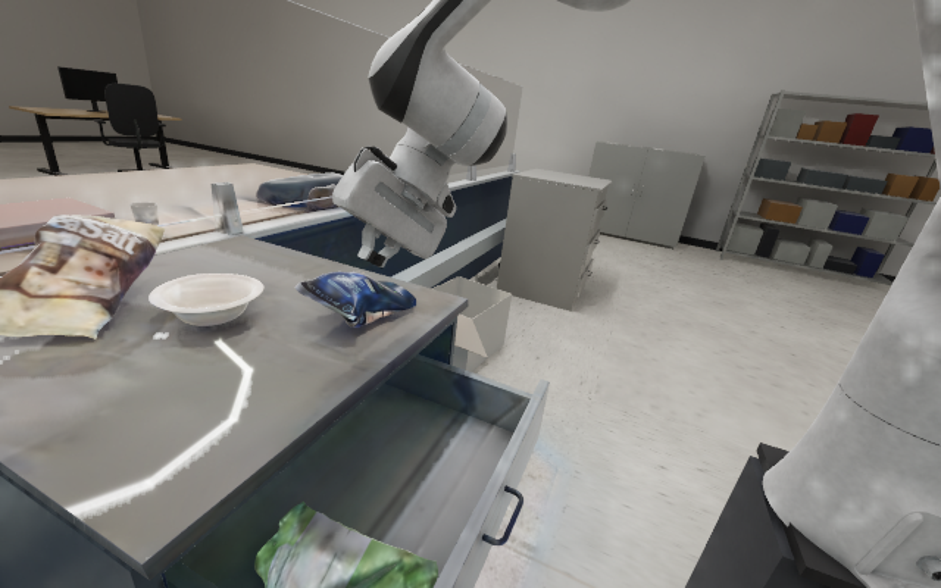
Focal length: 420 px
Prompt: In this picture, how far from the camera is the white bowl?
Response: approx. 704 mm

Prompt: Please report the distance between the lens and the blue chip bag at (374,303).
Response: approx. 691 mm

